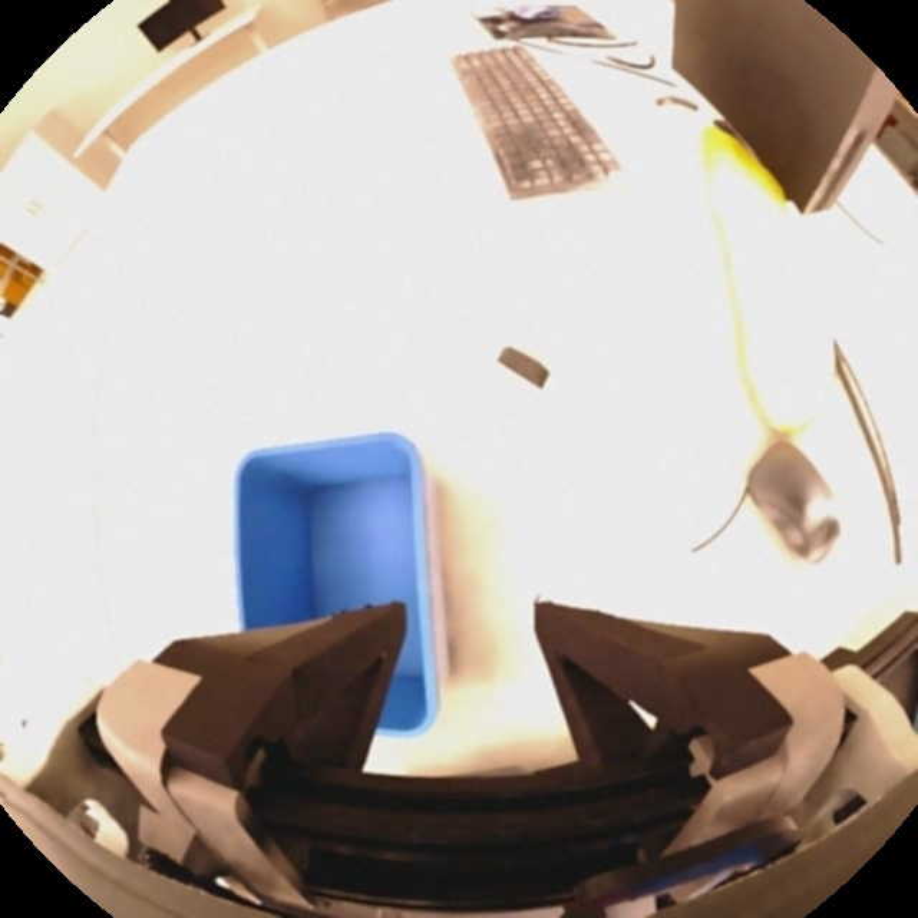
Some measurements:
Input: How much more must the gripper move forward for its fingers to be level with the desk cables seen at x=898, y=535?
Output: Close to 6.7 centimetres.
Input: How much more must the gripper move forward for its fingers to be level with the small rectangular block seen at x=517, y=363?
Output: Close to 17.4 centimetres.
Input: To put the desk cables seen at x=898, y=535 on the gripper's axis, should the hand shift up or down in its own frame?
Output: For pointing at the desk cables seen at x=898, y=535, the required vertical shift in the gripper frame is down.
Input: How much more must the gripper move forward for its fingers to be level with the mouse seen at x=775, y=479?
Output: Close to 10.3 centimetres.
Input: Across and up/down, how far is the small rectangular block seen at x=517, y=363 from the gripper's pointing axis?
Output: Move the gripper 3.8 centimetres right and 8.9 centimetres up.
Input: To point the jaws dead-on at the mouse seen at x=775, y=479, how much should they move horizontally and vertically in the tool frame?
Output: To center the mouse seen at x=775, y=479 on the tool axis, the gripper moves 21.9 centimetres right and 1.8 centimetres up.
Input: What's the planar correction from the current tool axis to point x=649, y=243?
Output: To line the gripper up with point x=649, y=243 in its own frame, it should move 16.6 centimetres right and 21.0 centimetres up.
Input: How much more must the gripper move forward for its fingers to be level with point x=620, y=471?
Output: Close to 14.8 centimetres.
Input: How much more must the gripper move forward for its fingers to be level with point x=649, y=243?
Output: Close to 21.1 centimetres.
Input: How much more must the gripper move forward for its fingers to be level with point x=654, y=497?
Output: Close to 13.7 centimetres.
